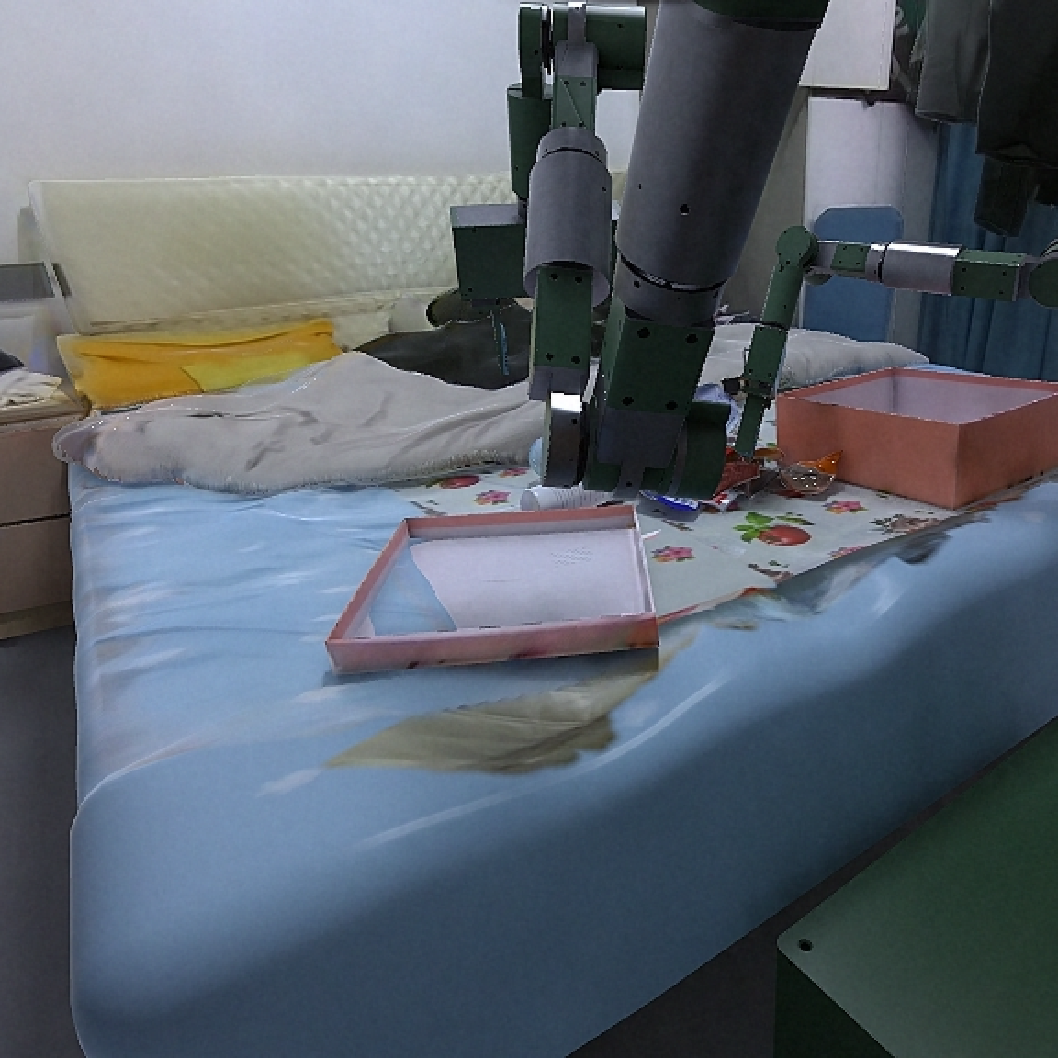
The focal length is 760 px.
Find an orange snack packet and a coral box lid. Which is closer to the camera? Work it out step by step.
Orange snack packet: pixel (798, 480), depth ~ 107.0 cm
Coral box lid: pixel (539, 555), depth ~ 92.4 cm
Depths: 92.4 < 107.0
Closer to the camera: coral box lid
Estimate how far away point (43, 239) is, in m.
1.879
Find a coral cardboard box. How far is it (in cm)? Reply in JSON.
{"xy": [924, 458], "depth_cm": 99.1}
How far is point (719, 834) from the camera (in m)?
0.662
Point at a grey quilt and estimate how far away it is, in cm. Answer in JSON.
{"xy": [375, 414], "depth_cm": 139.1}
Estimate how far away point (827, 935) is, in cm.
67.5
